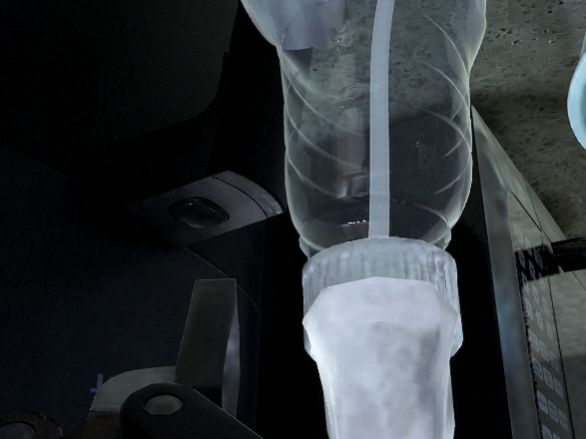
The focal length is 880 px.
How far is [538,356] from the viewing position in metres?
0.454

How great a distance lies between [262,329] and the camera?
19.70 inches

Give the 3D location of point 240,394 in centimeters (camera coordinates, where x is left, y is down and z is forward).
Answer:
(2.0, 6.6, 33.6)

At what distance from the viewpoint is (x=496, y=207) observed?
0.468 meters

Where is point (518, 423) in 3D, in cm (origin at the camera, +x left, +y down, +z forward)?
(-10.5, 9.5, 41.1)

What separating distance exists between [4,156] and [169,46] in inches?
4.03

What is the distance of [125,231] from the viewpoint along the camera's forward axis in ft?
0.961

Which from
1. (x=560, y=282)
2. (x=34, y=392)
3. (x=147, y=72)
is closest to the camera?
(x=34, y=392)

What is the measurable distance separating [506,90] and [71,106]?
11.32 inches

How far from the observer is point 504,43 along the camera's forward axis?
459 mm

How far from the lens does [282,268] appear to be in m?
0.511

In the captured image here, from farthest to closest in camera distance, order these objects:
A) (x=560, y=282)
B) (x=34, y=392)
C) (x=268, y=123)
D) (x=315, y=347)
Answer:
(x=560, y=282) → (x=268, y=123) → (x=34, y=392) → (x=315, y=347)

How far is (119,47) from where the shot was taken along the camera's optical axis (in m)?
0.314

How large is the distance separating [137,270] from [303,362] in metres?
0.202

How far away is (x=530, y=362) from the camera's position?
0.437 metres

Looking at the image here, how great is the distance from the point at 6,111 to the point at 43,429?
6.81 inches

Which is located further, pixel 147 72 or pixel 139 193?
pixel 147 72

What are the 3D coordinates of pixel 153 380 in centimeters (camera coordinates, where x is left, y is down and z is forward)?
(2.1, 2.4, 13.2)

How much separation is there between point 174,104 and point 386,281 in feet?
0.687

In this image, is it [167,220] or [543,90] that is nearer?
[167,220]

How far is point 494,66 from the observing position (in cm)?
47.6

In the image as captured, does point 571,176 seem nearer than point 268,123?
No

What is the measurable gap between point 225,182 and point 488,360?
0.202 m
